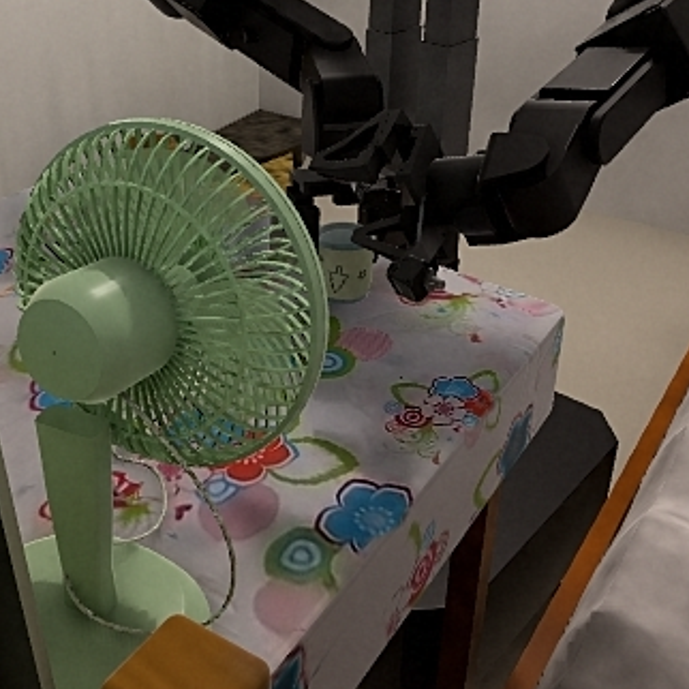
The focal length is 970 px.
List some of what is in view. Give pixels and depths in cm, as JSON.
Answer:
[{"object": "light green desk fan", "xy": [155, 283], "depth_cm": 56.6}]

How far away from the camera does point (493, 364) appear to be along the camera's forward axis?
977 mm

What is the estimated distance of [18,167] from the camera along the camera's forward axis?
2.567 metres

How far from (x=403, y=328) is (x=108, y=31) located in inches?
80.35

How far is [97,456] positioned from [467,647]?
822 mm

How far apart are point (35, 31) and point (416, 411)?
6.552 ft

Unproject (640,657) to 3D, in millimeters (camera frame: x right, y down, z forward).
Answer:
(279, 292, 955)

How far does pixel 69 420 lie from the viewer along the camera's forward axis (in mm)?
619

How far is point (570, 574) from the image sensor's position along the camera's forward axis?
52.21 inches

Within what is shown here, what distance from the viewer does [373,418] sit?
896mm

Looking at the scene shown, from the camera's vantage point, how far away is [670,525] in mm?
1121

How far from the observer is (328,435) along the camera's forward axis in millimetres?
872

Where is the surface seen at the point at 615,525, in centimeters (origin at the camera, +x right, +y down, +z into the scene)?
(38.1, 25.1, 140.8)

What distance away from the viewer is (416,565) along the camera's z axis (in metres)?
0.858

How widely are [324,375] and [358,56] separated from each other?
32.8cm
